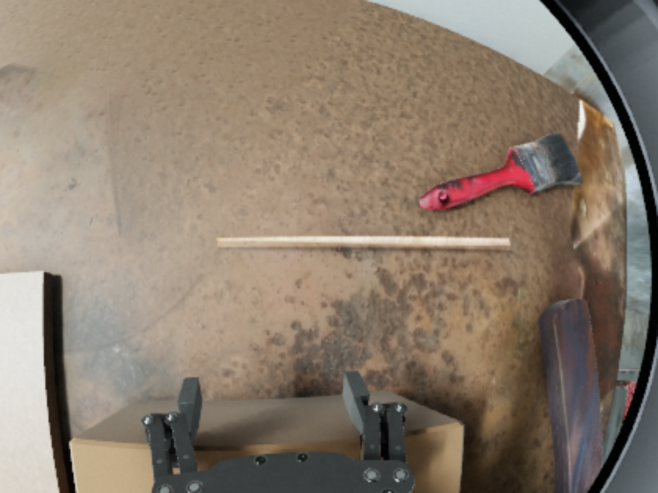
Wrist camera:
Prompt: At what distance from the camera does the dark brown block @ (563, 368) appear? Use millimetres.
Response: 291 millimetres.

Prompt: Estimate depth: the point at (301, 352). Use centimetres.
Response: 27.1 centimetres.

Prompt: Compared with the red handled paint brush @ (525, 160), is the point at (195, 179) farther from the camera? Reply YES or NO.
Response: NO.

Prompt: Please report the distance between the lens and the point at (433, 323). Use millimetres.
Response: 297 millimetres.

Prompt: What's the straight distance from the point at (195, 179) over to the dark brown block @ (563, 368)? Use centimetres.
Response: 36.3 centimetres.

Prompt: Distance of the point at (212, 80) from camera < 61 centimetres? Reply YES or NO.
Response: YES.

